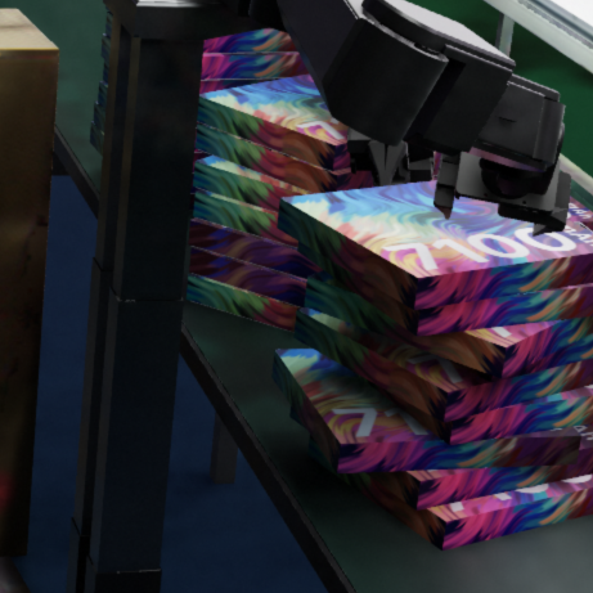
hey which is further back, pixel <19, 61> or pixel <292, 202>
pixel <19, 61>
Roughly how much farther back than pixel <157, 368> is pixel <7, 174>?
about 1.03 m
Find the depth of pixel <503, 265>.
about 2.24 m
